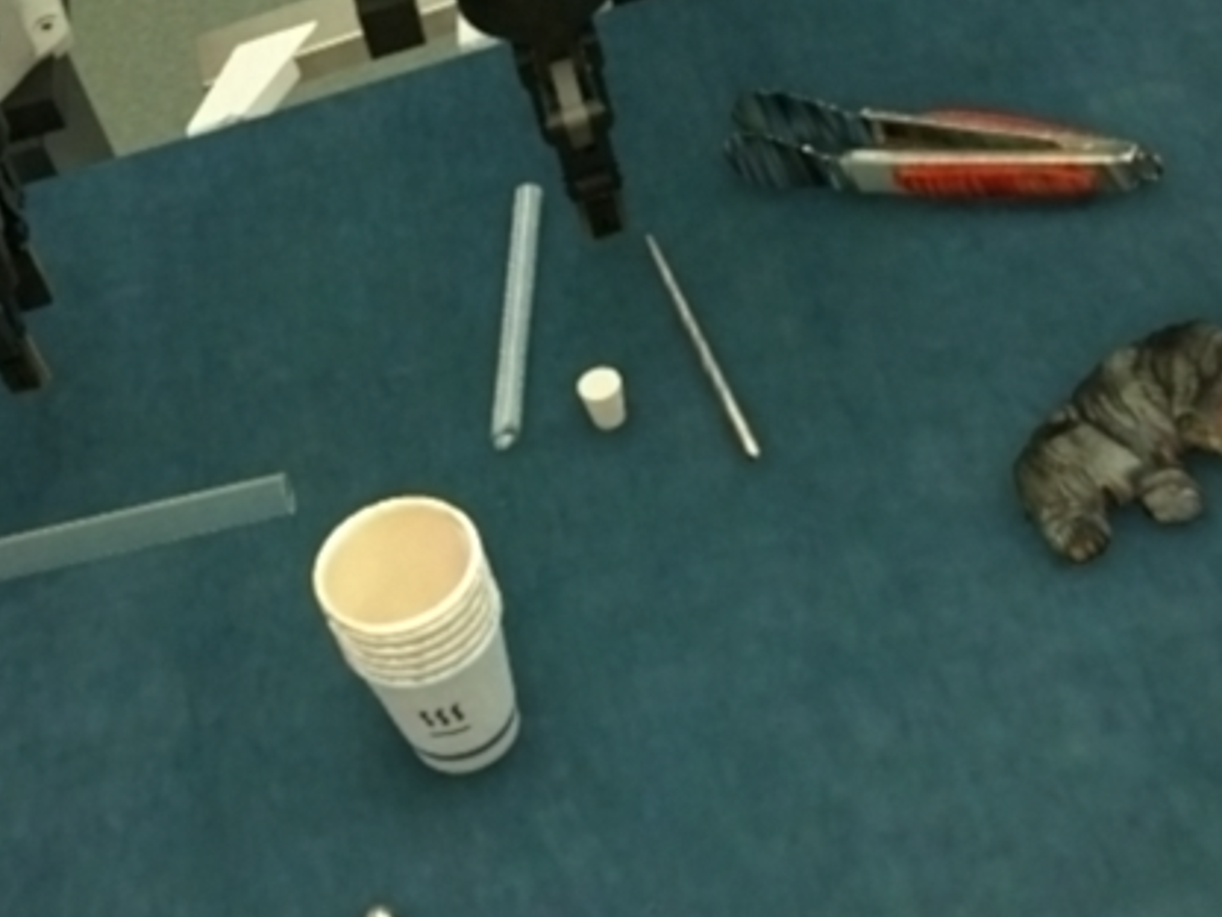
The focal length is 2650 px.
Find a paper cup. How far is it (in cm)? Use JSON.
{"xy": [421, 548], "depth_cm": 120.3}
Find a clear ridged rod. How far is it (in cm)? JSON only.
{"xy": [524, 289], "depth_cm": 141.6}
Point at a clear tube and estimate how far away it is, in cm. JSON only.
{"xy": [271, 489], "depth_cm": 136.1}
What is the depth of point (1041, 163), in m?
1.35
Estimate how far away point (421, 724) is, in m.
1.20
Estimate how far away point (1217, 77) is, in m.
1.39
